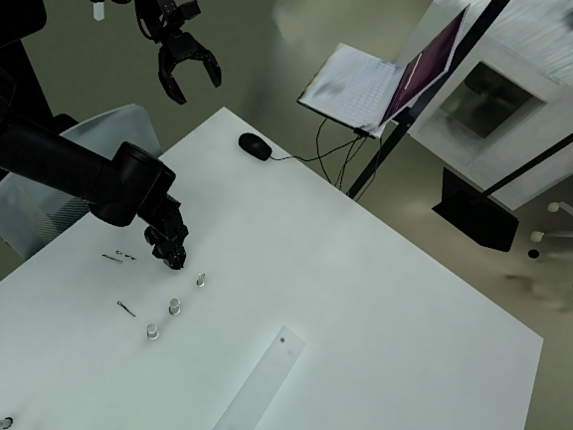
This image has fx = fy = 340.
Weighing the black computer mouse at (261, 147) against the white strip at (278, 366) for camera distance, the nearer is the white strip.
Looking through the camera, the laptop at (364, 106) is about 107cm away.
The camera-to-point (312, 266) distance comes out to 96cm.
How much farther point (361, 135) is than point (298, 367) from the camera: 18cm.
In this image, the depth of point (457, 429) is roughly 87cm.
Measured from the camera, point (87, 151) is 48cm away.
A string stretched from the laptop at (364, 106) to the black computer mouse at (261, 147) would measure 34cm.
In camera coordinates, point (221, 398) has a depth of 74cm.
